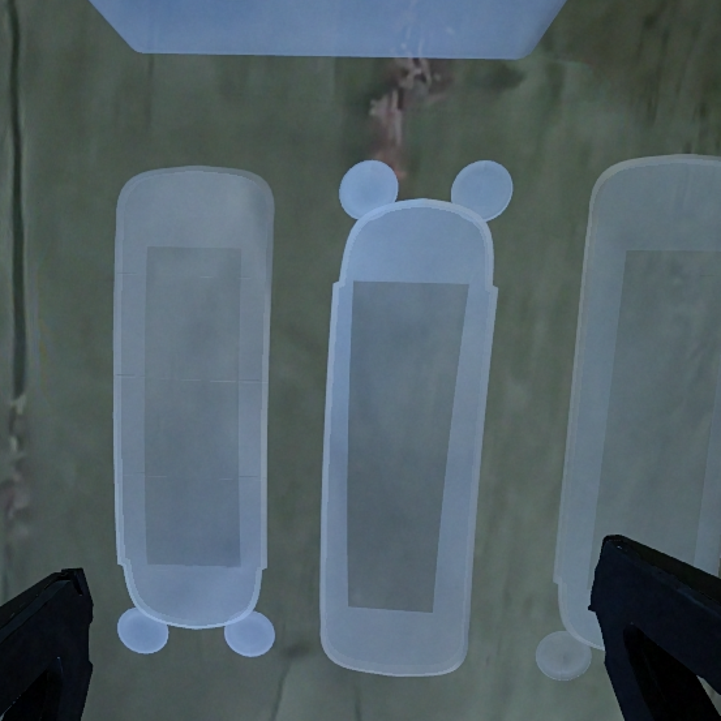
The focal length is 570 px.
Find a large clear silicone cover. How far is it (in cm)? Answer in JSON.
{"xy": [192, 267], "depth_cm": 22.8}
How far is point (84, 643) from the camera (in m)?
0.095
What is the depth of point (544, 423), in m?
0.233
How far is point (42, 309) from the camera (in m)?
0.247
